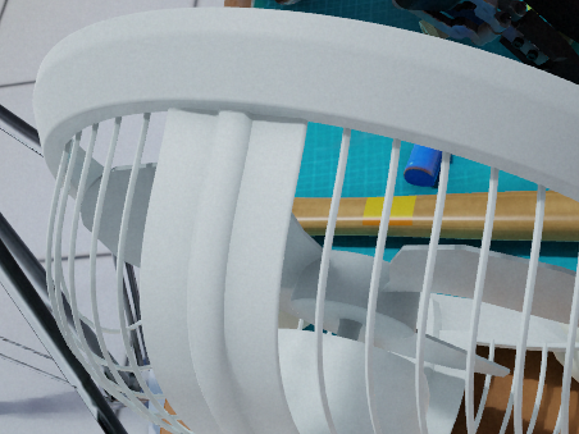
Depth estimate for the spot at <446, 126>, please.
(A) 0.468 meters (B) 0.270 meters

B

Which one is closer up, the spot at <250, 67> or the spot at <575, 374>?
(A) the spot at <250, 67> (B) the spot at <575, 374>

A

From the spot at <196, 320>, how far is the spot at <250, 67>?
(A) 0.070 meters (B) 0.039 meters

A

Tell me how much more distant the spot at <314, 229> is than the spot at <196, 320>.
(A) 0.270 meters (B) 0.528 meters (C) 1.032 meters

A

The spot at <314, 229> and the spot at <575, 374>: distance?
(A) 0.110 meters (B) 0.165 meters

B

What distance separates the spot at <249, 407> from the camera?
(A) 0.545 meters (B) 0.164 meters (C) 0.299 meters (D) 0.992 meters

C

Need depth of the spot at <428, 222> from the camera.
(A) 0.528 meters (B) 0.964 meters

A

How far is the spot at <428, 222> to the spot at <446, 126>?
(A) 0.053 meters (B) 0.262 meters (C) 0.090 meters (D) 0.154 meters

B

